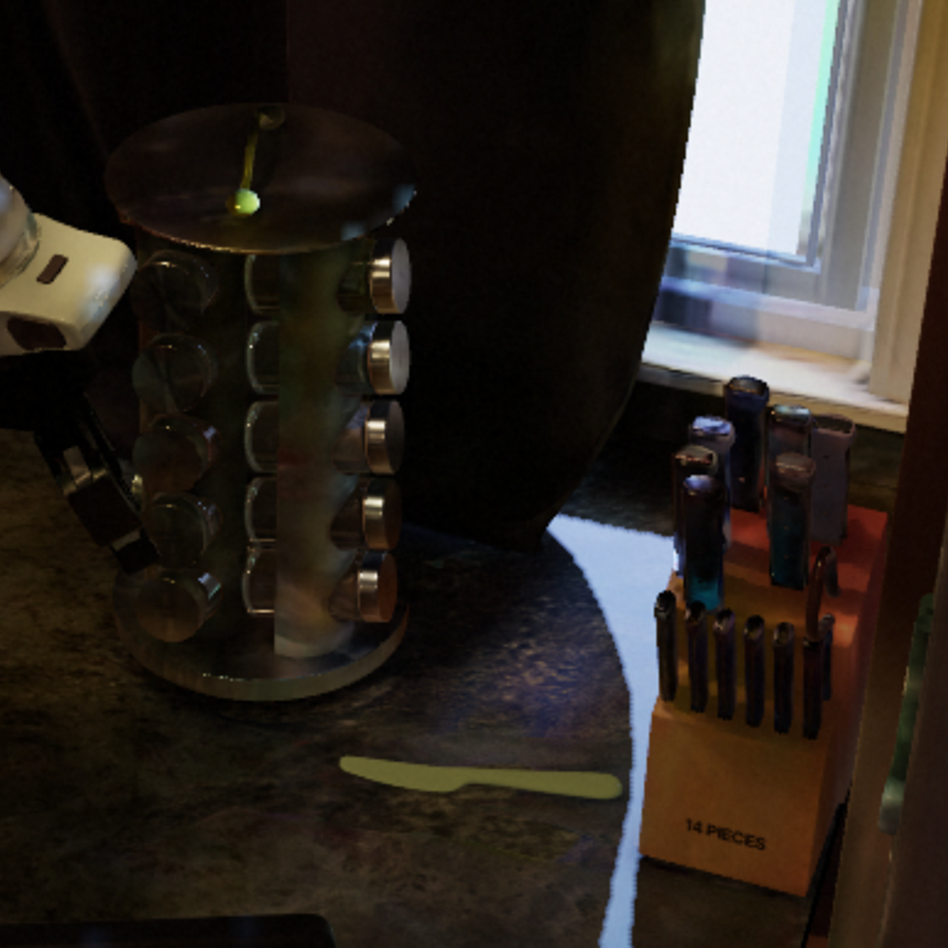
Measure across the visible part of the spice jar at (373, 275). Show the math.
Physical span ≈ 4.3 cm
Edges: (373, 240), (373, 313)
Apparent span = 313 − 240 = 73 px
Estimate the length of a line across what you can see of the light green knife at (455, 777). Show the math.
Physical span ≈ 17.1 cm
Edges: (343, 770), (622, 788)
Apparent span = √((622 − 343)² + (788 − 770)²) = 280 px
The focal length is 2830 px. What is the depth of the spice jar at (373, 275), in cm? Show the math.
Depth = focal length × physical span / apparent span = 2830 × 4.3 / 73 = 166.7 cm
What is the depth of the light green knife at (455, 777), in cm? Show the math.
Depth = focal length × physical span / apparent span = 2830 × 17.1 / 280 = 172.8 cm
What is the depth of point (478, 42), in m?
1.895
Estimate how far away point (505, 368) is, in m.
1.968
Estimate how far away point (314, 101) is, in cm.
190.3
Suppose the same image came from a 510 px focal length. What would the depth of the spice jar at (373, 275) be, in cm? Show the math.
Depth = focal length × physical span / apparent span = 510 × 4.3 / 73 = 30.0 cm
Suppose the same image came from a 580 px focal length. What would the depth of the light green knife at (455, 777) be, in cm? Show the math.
Depth = focal length × physical span / apparent span = 580 × 17.1 / 280 = 35.4 cm
